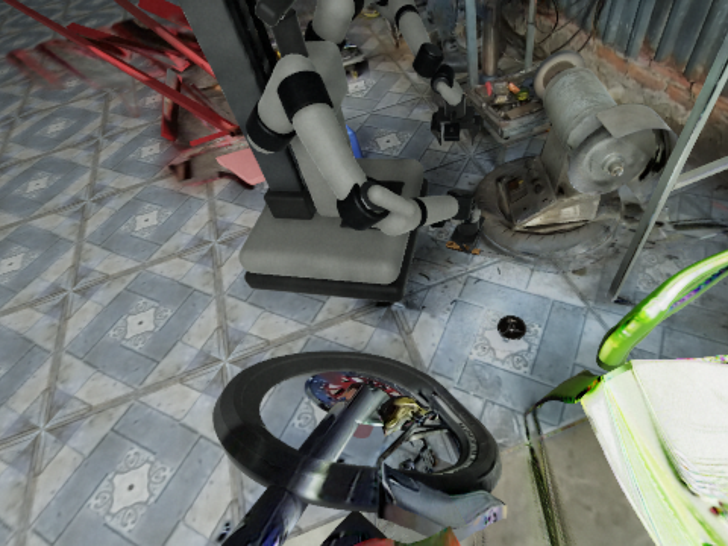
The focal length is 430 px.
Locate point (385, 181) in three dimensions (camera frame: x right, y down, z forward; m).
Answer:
(0.068, -0.280, 1.294)

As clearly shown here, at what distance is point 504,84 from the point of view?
1458 mm

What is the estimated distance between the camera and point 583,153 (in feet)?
2.988

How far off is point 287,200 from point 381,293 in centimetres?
37.0

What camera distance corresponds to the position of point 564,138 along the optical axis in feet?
3.291

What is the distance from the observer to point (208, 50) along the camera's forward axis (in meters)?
0.940

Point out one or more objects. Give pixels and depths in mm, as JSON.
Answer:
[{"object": "grey bench grinder", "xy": [625, 140], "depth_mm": 880}, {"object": "grey metal tray stand", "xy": [537, 119], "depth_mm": 1344}]

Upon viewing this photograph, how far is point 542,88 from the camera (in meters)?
1.206

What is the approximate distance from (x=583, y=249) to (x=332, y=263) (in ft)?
2.340

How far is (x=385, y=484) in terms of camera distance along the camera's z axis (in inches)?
21.20

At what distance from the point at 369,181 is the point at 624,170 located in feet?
2.028

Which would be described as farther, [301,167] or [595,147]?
[301,167]

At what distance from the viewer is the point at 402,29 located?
1.092 meters

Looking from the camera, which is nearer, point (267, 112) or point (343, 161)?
point (343, 161)

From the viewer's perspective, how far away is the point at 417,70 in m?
1.052

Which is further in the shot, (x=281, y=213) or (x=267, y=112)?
(x=281, y=213)

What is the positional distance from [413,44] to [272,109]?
0.451 meters

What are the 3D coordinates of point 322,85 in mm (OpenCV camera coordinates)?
(-75, -343, 788)
